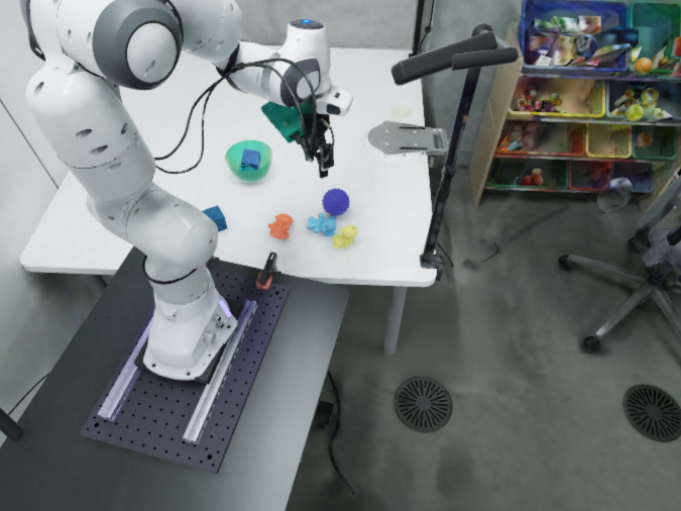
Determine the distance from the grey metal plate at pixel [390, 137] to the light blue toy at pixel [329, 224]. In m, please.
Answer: A straight line from the grey metal plate at pixel [390, 137] to the light blue toy at pixel [329, 224] would be 0.47 m long.
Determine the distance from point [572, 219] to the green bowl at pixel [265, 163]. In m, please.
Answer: A straight line from point [572, 219] to the green bowl at pixel [265, 163] would be 1.55 m long.
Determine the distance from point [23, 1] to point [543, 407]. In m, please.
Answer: A straight line from point [23, 1] to point [543, 407] would be 1.86 m long.
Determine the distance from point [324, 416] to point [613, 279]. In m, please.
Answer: A straight line from point [324, 416] to point [613, 279] would be 1.43 m long.
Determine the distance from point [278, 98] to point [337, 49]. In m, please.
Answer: A straight line from point [278, 98] to point [337, 49] would be 1.32 m long.
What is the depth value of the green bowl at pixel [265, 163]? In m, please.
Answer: The green bowl at pixel [265, 163] appears at a camera distance of 1.65 m.
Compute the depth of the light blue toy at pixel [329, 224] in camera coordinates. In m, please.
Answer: The depth of the light blue toy at pixel [329, 224] is 1.46 m.
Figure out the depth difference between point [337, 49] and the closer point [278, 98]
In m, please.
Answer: Seen from the camera, point [337, 49] lies further off than point [278, 98] by about 1.18 m.
